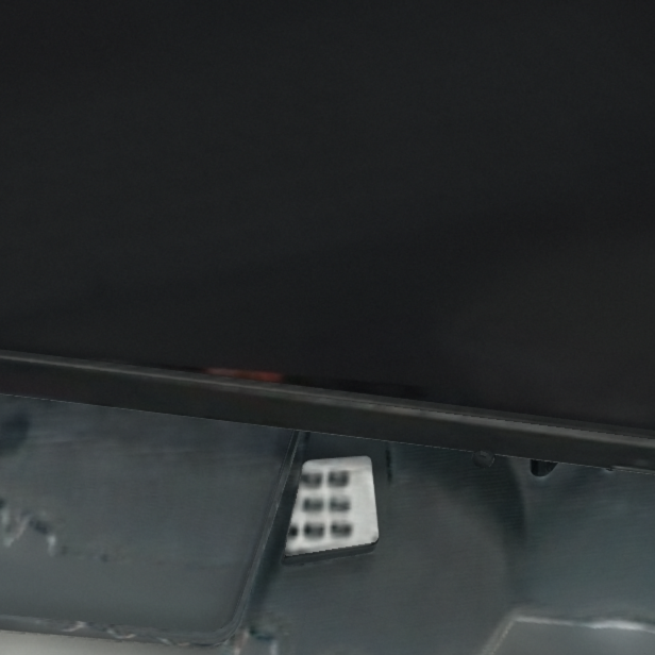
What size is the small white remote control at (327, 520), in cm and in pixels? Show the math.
Actual span ≈ 4.2 cm
Endpoints: (321, 459), (331, 559)
Span in pixels = √((331 - 321)² + (559 - 459)²) = 100 px
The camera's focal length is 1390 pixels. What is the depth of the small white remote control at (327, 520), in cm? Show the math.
Distance from the camera = focal length × actual span / span in pixels = 1390 × 4.2 / 100 = 58.4 cm
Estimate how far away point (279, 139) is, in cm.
38.3
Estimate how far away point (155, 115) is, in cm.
38.0
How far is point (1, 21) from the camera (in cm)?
35.8
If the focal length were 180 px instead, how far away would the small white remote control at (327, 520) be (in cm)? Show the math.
Distance from the camera = focal length × actual span / span in pixels = 180 × 4.2 / 100 = 7.6 cm
